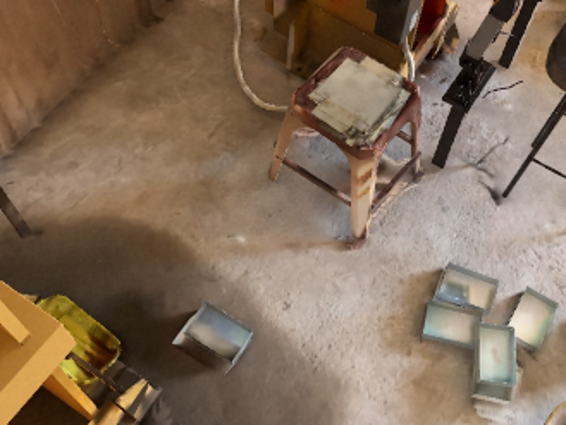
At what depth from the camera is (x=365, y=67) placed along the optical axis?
2.230m

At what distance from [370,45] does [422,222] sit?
0.716m

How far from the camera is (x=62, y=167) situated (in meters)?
2.678

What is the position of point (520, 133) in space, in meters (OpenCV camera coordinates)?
(0.968, -0.321, 2.778)

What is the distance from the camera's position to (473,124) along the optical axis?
2.795m

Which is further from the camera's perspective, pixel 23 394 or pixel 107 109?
pixel 107 109

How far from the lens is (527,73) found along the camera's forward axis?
9.603 feet

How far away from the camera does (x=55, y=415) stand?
2.268m

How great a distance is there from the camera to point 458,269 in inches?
97.49

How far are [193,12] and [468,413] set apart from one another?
1970mm

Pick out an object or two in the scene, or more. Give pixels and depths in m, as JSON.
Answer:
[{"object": "red stool", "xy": [356, 157], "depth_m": 2.186}, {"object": "grey metal tray", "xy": [542, 308], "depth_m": 2.428}, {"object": "metal sheet", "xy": [355, 102], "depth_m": 2.164}]

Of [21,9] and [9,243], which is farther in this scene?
[9,243]

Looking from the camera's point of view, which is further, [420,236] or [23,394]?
[420,236]

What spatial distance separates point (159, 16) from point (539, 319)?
6.483 ft

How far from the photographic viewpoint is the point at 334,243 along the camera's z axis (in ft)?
8.341

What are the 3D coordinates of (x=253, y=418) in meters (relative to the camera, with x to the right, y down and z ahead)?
(-0.086, 0.640, 2.260)

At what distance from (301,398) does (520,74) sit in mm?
1647

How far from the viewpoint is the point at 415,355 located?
2.353 m
